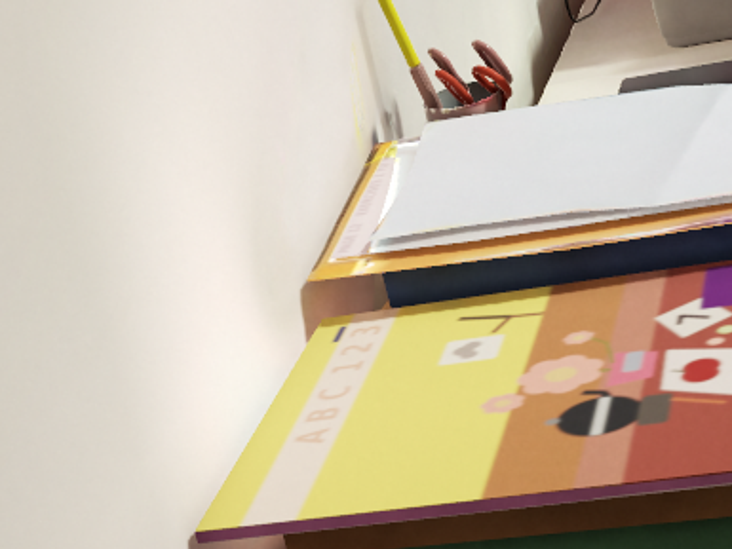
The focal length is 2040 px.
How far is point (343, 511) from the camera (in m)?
0.944
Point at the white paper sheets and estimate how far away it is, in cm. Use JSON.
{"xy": [615, 145], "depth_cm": 123.2}
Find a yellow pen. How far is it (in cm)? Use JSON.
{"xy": [419, 76], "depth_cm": 137.3}
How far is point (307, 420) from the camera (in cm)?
105.1
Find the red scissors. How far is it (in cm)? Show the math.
Position in the image: (478, 69)
Edges: (477, 64), (507, 98)
Apparent size = √((507 - 477)² + (98 - 64)²) = 45 px
True size ≈ 3.2 cm
Depth = focal length × true size / apparent size = 2040 × 3.2 / 45 = 145.1 cm
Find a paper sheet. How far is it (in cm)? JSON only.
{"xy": [472, 232], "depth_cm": 116.6}
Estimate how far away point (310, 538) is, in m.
1.010
